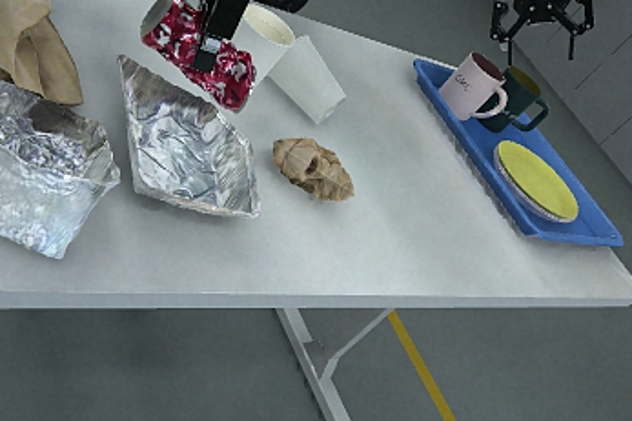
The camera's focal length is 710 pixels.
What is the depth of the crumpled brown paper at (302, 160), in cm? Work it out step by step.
Actual size ≈ 11.4 cm
Endpoints: (275, 142), (353, 194)
Size in pixels = √((353 - 275)² + (194 - 142)²) = 94 px
Distance = focal length · actual size / size in pixels = 710 · 11.4 / 94 = 86.1 cm
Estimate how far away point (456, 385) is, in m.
2.13
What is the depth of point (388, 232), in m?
0.94
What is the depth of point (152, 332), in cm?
165.0
